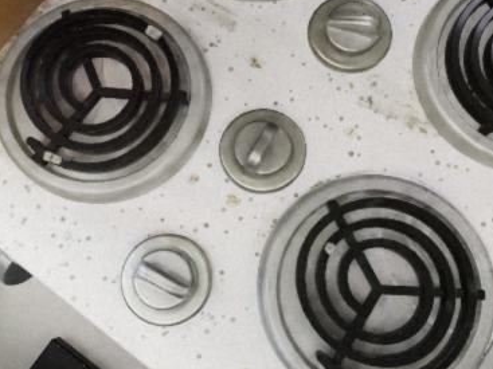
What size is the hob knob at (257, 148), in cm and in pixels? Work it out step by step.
Real size ≈ 3.4 cm
Opposite edges: (233, 148), (291, 148)
Size in pixels = 291 − 233 = 58 px
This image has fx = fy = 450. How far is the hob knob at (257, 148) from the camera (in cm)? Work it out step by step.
Distance from the camera = focal length × real size ÷ size in pixels = 450 × 3.4 ÷ 58 = 26.4 cm
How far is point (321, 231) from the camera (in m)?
0.260
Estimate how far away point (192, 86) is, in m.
0.273
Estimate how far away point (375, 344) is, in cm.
23.8
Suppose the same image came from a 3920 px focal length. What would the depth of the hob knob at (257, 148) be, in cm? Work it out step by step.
Distance from the camera = focal length × real size ÷ size in pixels = 3920 × 3.4 ÷ 58 = 229.8 cm
